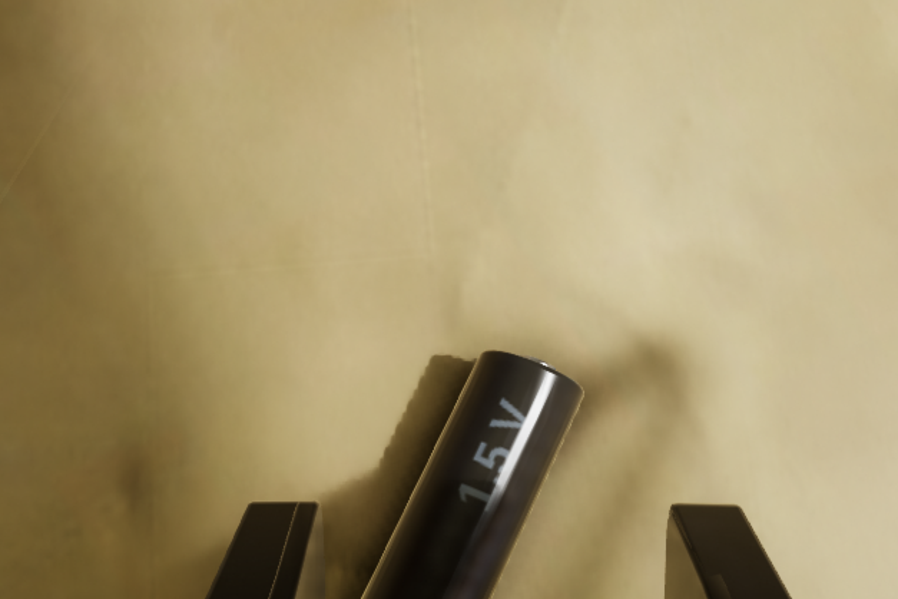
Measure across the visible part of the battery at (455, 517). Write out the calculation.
Physical size ≈ 1.5 cm
Edges: (411, 496), (515, 547)
Apparent size = √((515 - 411)² + (547 - 496)²) = 116 px
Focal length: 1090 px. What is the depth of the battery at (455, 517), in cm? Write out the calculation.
Depth = focal length · physical size / apparent size = 1090 · 1.5 / 116 = 14.1 cm
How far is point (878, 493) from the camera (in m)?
0.152
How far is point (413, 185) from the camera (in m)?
0.161
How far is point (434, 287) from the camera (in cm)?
15.8
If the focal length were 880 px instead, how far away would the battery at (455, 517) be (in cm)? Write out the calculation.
Depth = focal length · physical size / apparent size = 880 · 1.5 / 116 = 11.4 cm
